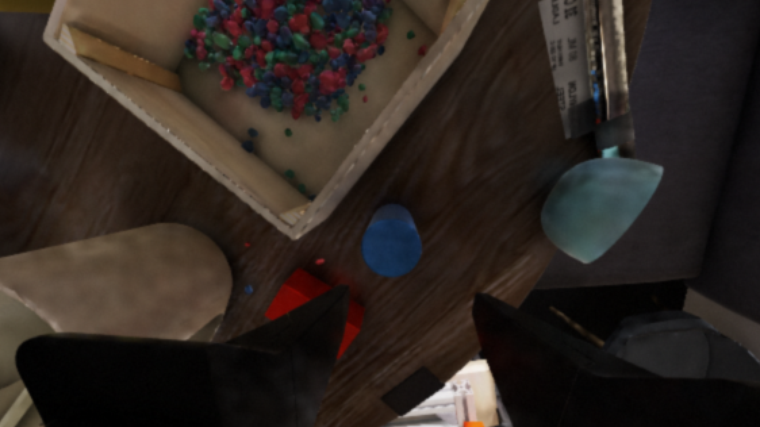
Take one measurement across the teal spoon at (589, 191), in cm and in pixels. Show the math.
Actual size ≈ 4.0 cm
Opposite edges: (565, 173), (631, 222)
Size in pixels = √((631 - 565)² + (222 - 173)²) = 82 px
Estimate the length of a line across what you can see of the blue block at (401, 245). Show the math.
Actual size ≈ 2.9 cm
Opposite edges: (366, 228), (420, 255)
Size in pixels = √((420 - 366)² + (255 - 228)²) = 60 px
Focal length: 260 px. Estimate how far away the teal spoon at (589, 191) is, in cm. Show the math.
Distance from the camera = focal length × actual size / size in pixels = 260 × 4.0 / 82 = 12.7 cm
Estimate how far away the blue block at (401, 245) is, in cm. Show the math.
Distance from the camera = focal length × actual size / size in pixels = 260 × 2.9 / 60 = 12.6 cm
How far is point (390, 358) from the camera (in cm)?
21.3
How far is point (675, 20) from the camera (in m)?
0.642
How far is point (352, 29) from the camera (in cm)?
14.3
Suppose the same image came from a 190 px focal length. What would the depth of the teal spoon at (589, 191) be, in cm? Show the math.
Distance from the camera = focal length × actual size / size in pixels = 190 × 4.0 / 82 = 9.3 cm
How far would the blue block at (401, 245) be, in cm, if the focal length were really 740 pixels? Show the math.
Distance from the camera = focal length × actual size / size in pixels = 740 × 2.9 / 60 = 35.8 cm
